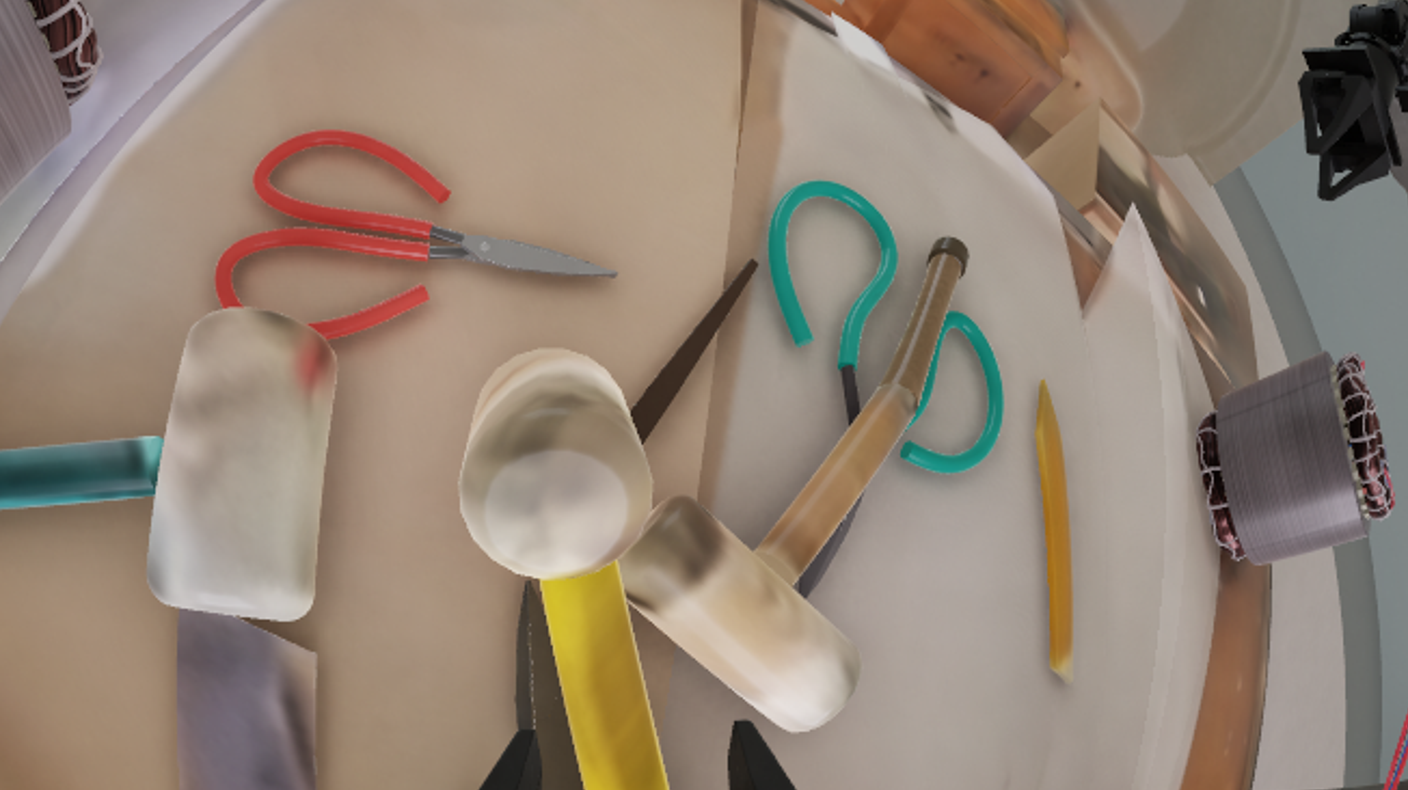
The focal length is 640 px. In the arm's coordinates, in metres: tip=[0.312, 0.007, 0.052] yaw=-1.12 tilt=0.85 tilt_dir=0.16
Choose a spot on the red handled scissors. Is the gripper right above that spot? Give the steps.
Red handled scissors: at (400, 160)
Spot straight below the gripper: (579, 714)
Offset right in the image ≈ -0.075 m
Offset up in the image ≈ 0.195 m
Image right, in the arm's axes = (cos(yaw), sin(yaw)) = (cos(-1.12), sin(-1.12)) = (0.436, -0.900)
Image up, in the arm's axes = (-sin(yaw), cos(yaw)) = (0.900, 0.436)
Move = offset right * image right + offset up * image up = -0.075 * (0.436, -0.900) + 0.195 * (0.900, 0.436) = (0.143, 0.153) m
Target = tip + move = (0.312, 0.007) + (0.143, 0.153) = (0.455, 0.160) m
Length of the move = sqrt(0.143^2 + 0.153^2) = 0.209 m
Lined up (within 0.02 m)? 0.209 >= 0.02, so no
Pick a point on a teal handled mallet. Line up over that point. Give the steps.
Teal handled mallet: at (208, 491)
Spot straight below the gripper: (579, 714)
Offset right in the image ≈ -0.100 m
Offset up in the image ≈ 0.048 m
Image right, in the arm's axes = (cos(yaw), sin(yaw)) = (cos(-1.12), sin(-1.12)) = (0.436, -0.900)
Image up, in the arm's axes = (-sin(yaw), cos(yaw)) = (0.900, 0.436)
Move = offset right * image right + offset up * image up = -0.100 * (0.436, -0.900) + 0.048 * (0.900, 0.436) = (0.000, 0.111) m
Target = tip + move = (0.312, 0.007) + (0.000, 0.111) = (0.312, 0.118) m
Length of the move = sqrt(0.000^2 + 0.111^2) = 0.111 m
Lined up before moving (within 0.02 m)? 0.111 >= 0.02, so no
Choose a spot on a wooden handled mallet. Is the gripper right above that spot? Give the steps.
Wooden handled mallet: at (713, 573)
Spot straight below the gripper: (579, 714)
Offset right in the image ≈ 0.037 m
Offset up in the image ≈ 0.040 m
Image right, in the arm's axes = (cos(yaw), sin(yaw)) = (cos(-1.12), sin(-1.12)) = (0.436, -0.900)
Image up, in the arm's axes = (-sin(yaw), cos(yaw)) = (0.900, 0.436)
Move = offset right * image right + offset up * image up = 0.037 * (0.436, -0.900) + 0.040 * (0.900, 0.436) = (0.052, -0.016) m
Target = tip + move = (0.312, 0.007) + (0.052, -0.016) = (0.364, -0.009) m
Length of the move = sqrt(0.052^2 + (-0.016)^2) = 0.054 m
Lined up (within 0.02 m)? 0.054 >= 0.02, so no
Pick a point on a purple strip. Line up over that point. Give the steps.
Purple strip: at (266, 704)
Spot straight below the gripper: (579, 714)
Offset right in the image ≈ -0.092 m
Offset up in the image ≈ -0.008 m
Image right, in the arm's axes = (cos(yaw), sin(yaw)) = (cos(-1.12), sin(-1.12)) = (0.436, -0.900)
Image up, in the arm's axes = (-sin(yaw), cos(yaw)) = (0.900, 0.436)
Move = offset right * image right + offset up * image up = -0.092 * (0.436, -0.900) + (-0.008) * (0.900, 0.436) = (-0.047, 0.079) m
Target = tip + move = (0.312, 0.007) + (-0.047, 0.079) = (0.265, 0.086) m
Length of the move = sqrt((-0.047)^2 + 0.079^2) = 0.092 m
Lined up before moving (within 0.02 m)? 0.092 >= 0.02, so no
